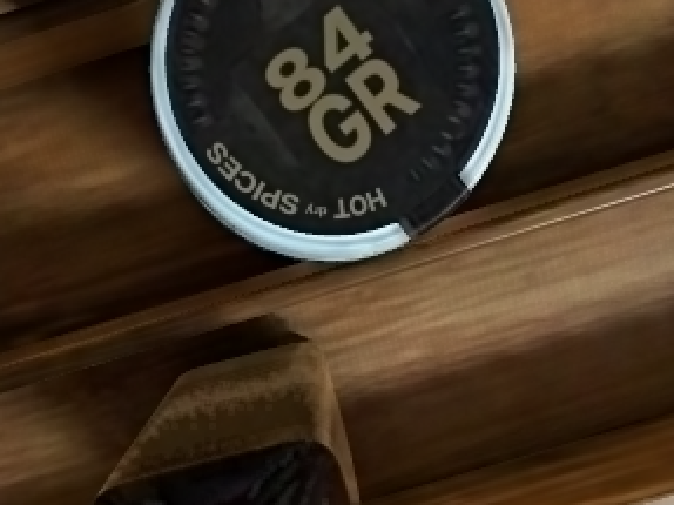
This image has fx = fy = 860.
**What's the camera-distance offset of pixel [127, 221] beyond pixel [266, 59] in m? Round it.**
The offset in depth of pixel [127, 221] relative to pixel [266, 59] is 0.09 m.

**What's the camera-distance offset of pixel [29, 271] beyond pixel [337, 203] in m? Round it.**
The offset in depth of pixel [29, 271] relative to pixel [337, 203] is 0.08 m.

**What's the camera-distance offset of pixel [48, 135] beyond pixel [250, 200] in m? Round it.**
The offset in depth of pixel [48, 135] relative to pixel [250, 200] is 0.08 m.

